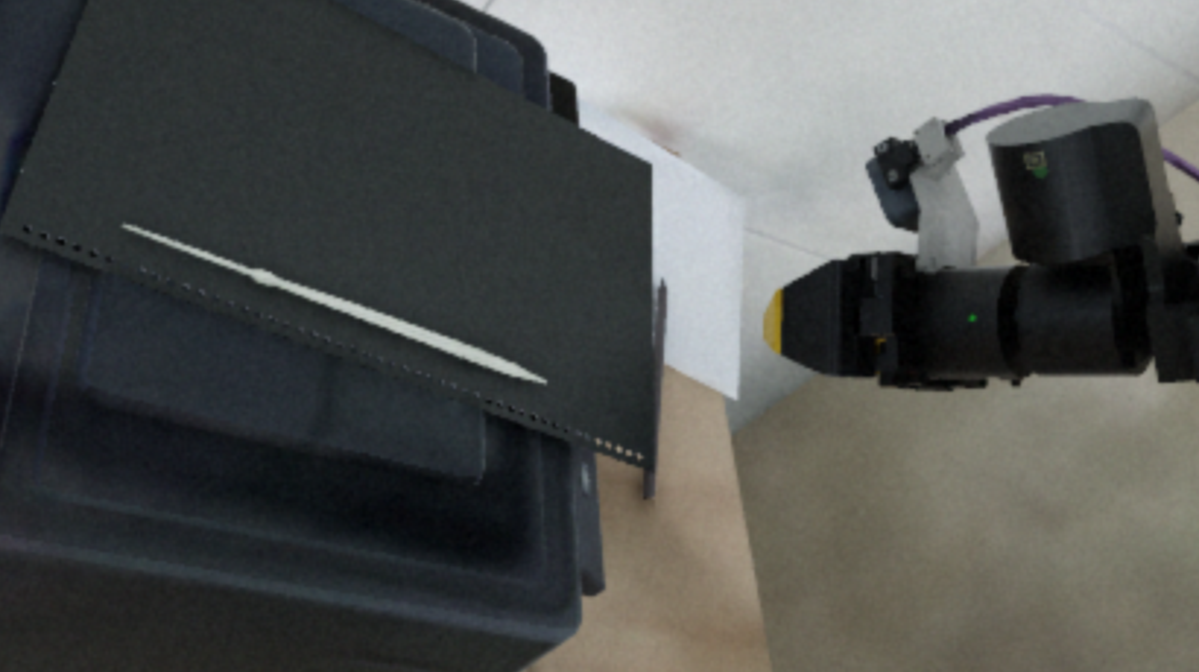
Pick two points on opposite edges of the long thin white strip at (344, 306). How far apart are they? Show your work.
Actual span ≈ 19.1 cm
Opposite edges: (124, 225), (546, 381)
Span in pixels = sqrt((546 - 124)^2 + (381 - 225)^2) = 450 px
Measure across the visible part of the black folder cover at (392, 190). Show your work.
Actual span ≈ 29.3 cm
Opposite edges: (64, 64), (651, 289)
Span in pixels = sqrt((651 - 64)^2 + (289 - 64)^2) = 629 px
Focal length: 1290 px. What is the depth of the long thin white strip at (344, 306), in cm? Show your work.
Depth = focal length * actual span / span in pixels = 1290 * 19.1 / 450 = 54.8 cm
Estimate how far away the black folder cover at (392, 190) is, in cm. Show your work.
Depth = focal length * actual span / span in pixels = 1290 * 29.3 / 629 = 60.1 cm
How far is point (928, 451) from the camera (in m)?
1.23
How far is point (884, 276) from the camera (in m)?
0.64
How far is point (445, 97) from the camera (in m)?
0.67
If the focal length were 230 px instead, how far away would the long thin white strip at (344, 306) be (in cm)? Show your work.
Depth = focal length * actual span / span in pixels = 230 * 19.1 / 450 = 9.8 cm
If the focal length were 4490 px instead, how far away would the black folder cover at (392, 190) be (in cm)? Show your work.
Depth = focal length * actual span / span in pixels = 4490 * 29.3 / 629 = 209.2 cm
